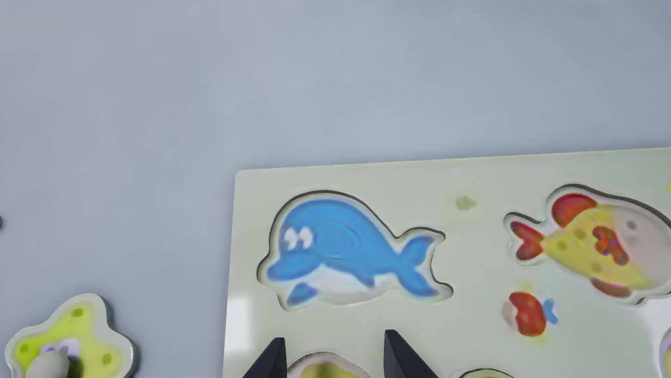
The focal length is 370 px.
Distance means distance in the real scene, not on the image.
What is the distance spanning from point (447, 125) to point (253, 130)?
9.8 centimetres

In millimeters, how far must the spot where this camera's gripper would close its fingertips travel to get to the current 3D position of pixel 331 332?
30

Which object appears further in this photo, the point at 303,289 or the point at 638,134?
the point at 638,134

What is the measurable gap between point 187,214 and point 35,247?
0.07 metres

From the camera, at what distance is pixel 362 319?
140 mm

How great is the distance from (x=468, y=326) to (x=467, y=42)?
156mm

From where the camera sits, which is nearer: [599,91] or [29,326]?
[29,326]

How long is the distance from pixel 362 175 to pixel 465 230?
0.05 m

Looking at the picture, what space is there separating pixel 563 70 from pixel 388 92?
9.7 centimetres

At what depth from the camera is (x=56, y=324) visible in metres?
0.14

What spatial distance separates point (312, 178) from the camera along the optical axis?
0.550ft

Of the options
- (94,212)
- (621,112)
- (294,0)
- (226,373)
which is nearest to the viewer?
(226,373)

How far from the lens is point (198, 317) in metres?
0.15

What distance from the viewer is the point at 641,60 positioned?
205 mm

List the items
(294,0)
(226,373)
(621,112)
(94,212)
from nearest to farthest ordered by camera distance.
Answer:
(226,373) < (94,212) < (621,112) < (294,0)

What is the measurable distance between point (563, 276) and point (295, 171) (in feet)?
0.39

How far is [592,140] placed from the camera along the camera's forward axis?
18.2 centimetres

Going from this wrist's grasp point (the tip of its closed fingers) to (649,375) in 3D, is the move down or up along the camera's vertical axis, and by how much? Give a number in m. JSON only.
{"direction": "down", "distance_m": 0.018}

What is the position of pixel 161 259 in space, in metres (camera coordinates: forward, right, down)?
(0.158, -0.074, 0.030)

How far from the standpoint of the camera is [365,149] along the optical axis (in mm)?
181

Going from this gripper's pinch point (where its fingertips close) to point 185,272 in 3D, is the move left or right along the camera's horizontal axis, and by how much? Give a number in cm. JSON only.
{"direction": "left", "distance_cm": 6.2}

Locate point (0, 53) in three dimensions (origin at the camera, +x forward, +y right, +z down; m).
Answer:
(0.213, -0.192, -0.077)

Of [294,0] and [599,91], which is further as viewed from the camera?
[294,0]

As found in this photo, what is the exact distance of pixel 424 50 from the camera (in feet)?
0.69

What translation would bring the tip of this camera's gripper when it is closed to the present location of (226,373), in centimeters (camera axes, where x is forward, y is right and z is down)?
(2.3, -3.9, 1.8)

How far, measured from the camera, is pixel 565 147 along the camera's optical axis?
181 mm

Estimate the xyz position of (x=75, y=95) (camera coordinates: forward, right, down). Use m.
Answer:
(0.199, -0.138, -0.050)
